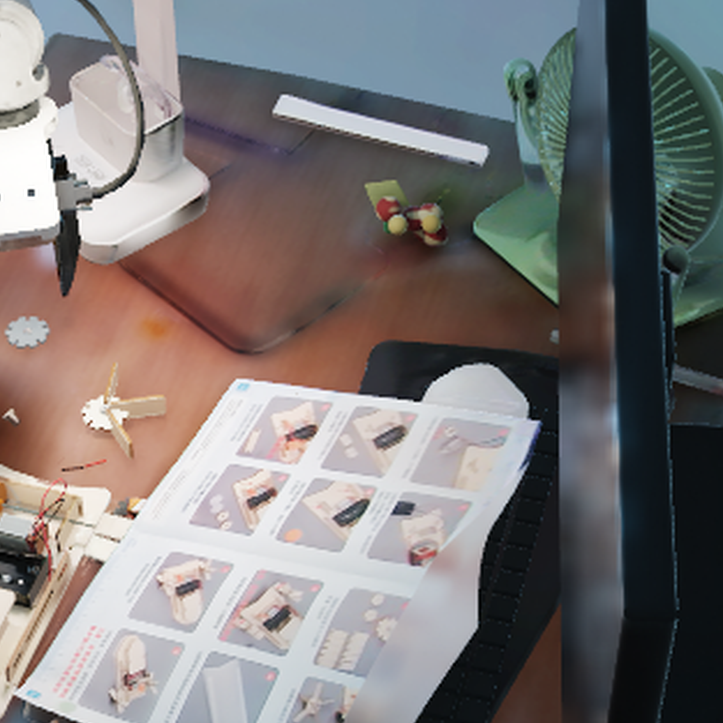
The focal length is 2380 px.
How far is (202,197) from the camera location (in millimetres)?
1601

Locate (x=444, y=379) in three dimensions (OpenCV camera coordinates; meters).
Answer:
(0.051, 0.011, 1.460)

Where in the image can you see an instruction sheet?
(338, 509)

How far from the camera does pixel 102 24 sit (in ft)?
4.468

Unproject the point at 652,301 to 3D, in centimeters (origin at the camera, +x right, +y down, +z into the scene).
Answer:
(12.0, -2.5, 98.7)

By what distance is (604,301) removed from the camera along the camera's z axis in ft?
3.430

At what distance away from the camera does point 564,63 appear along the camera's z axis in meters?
1.537

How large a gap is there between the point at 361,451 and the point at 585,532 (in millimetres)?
342

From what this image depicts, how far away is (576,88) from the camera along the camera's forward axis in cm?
131.6

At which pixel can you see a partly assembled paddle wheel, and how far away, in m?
(102,407), 1.476 m

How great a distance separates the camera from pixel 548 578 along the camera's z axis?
1.381 m

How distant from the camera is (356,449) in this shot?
142.7cm

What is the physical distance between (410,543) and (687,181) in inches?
12.13

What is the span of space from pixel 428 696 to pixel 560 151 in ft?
1.431

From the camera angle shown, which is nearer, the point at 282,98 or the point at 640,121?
the point at 640,121

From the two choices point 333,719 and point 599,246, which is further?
point 333,719

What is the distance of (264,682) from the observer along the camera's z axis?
130.9 cm

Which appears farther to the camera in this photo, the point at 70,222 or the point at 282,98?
the point at 282,98

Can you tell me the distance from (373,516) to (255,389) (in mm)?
153

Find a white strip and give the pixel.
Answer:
(370, 130)
